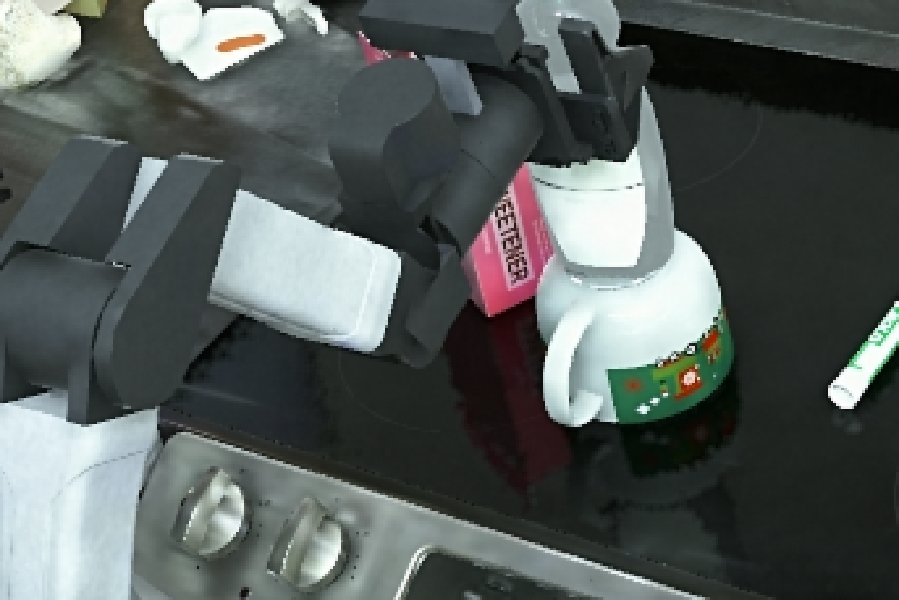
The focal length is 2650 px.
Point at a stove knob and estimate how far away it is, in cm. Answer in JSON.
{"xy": [300, 546], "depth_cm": 163.6}
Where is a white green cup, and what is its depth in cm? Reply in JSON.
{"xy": [677, 323], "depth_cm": 164.8}
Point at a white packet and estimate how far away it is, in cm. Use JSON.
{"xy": [224, 40], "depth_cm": 217.9}
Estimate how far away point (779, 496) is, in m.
1.589
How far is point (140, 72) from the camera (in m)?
2.195
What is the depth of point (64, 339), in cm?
120.7
